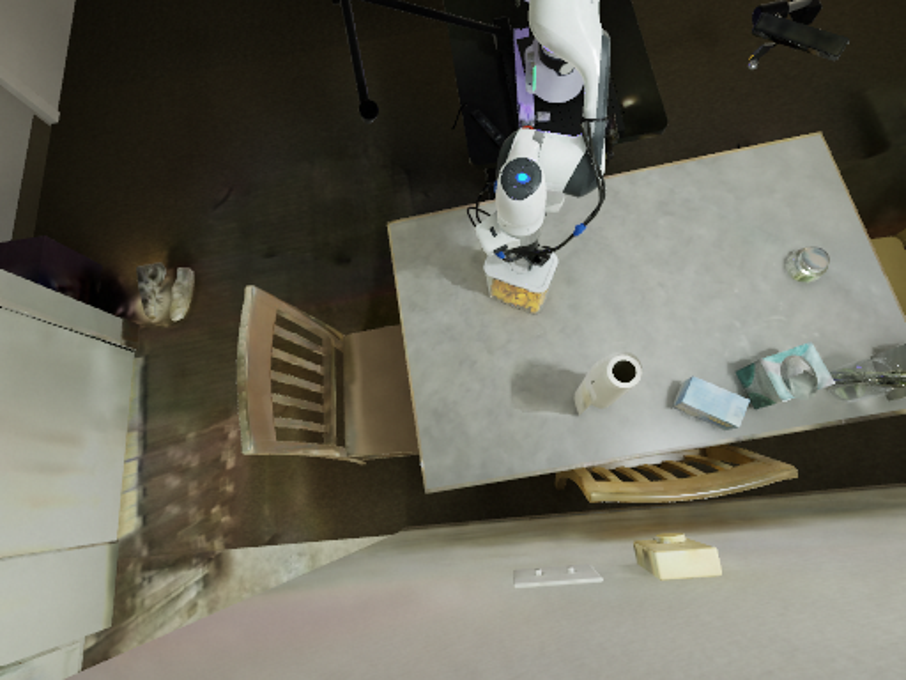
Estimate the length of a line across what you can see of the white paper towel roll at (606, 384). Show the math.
True size ≈ 8.3 cm
Endpoints: (592, 366), (617, 398)
Size in pixels = √((617 - 592)² + (398 - 366)²) = 41 px
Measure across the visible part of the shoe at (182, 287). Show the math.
True size ≈ 24.8 cm
Endpoints: (178, 320), (185, 267)
Size in pixels = √((185 - 178)² + (320 - 267)²) = 53 px
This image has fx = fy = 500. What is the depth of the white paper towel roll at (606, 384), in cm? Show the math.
Distance from the camera = focal length × true size / size in pixels = 500 × 8.3 / 41 = 101.2 cm
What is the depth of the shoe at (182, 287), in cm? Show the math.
Distance from the camera = focal length × true size / size in pixels = 500 × 24.8 / 53 = 234.0 cm
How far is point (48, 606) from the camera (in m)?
1.71
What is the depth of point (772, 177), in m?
1.32
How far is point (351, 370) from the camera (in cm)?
164.2
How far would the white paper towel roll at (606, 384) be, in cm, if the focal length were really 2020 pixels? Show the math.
Distance from the camera = focal length × true size / size in pixels = 2020 × 8.3 / 41 = 408.9 cm
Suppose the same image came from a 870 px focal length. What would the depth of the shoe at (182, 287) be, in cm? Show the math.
Distance from the camera = focal length × true size / size in pixels = 870 × 24.8 / 53 = 407.1 cm
